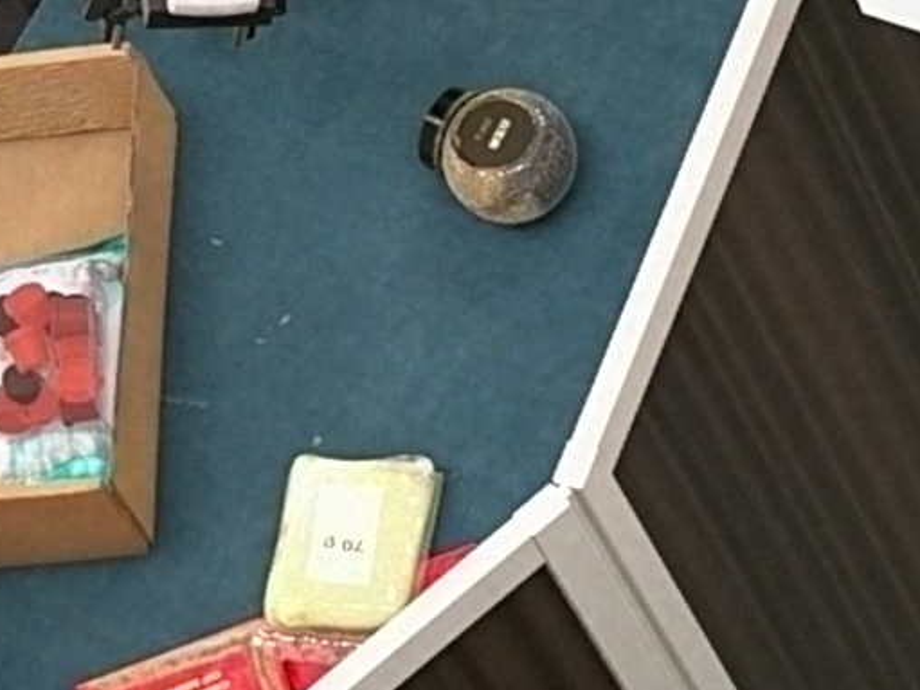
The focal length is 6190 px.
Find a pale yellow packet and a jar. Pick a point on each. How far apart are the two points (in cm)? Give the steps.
Pale yellow packet: at (353, 526), depth ≈ 446.0 cm
Jar: at (503, 139), depth ≈ 452.8 cm
Gap in the image plane ≈ 30.1 cm
Depth gap = 452.8 - 446.0 = 6.8 cm
Straight-line distance = sqrt(gap in the image plane^2 + depth gap^2) = sqrt(30.1^2 + 6.8^2) = 30.9 cm
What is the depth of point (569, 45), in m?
4.631
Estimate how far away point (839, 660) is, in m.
3.757
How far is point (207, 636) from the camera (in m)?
4.493
